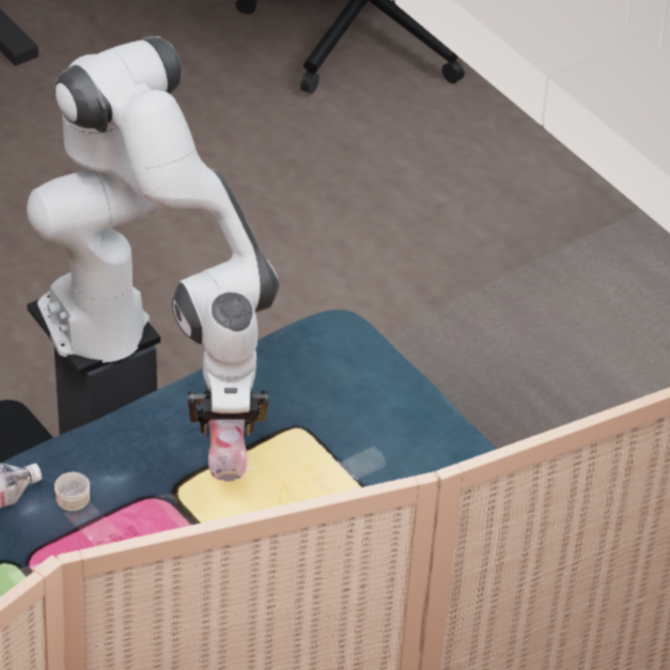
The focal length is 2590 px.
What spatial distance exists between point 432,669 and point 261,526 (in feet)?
1.427

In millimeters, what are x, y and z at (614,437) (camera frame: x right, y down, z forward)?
(358, 131, 3302)

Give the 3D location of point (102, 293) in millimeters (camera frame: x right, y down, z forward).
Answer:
(-416, -74, 4621)

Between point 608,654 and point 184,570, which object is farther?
point 608,654

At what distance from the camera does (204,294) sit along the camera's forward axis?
13.981ft

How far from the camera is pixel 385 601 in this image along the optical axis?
330.6 centimetres

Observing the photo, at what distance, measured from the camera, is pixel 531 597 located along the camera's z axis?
3446mm

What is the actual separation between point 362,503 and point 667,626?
2.286ft

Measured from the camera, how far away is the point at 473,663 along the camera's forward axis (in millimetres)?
3481

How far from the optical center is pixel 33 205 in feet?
14.682

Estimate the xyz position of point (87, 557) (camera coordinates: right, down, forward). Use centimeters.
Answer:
(-29.4, 26.3, 306.2)

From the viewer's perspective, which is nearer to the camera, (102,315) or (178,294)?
(178,294)

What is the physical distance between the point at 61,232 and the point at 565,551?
139.9 centimetres

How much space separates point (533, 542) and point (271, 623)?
14.37 inches

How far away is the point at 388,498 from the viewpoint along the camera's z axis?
316.3 centimetres

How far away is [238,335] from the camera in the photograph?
421.7cm

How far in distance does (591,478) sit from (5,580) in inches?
53.36

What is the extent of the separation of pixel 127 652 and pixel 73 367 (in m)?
1.556

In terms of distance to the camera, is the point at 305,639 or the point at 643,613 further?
the point at 643,613

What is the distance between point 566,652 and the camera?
3575 mm

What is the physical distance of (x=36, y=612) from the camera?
307.3cm

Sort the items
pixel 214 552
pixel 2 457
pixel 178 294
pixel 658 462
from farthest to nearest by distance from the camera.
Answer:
1. pixel 2 457
2. pixel 178 294
3. pixel 658 462
4. pixel 214 552

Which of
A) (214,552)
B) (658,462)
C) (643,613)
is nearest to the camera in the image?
(214,552)
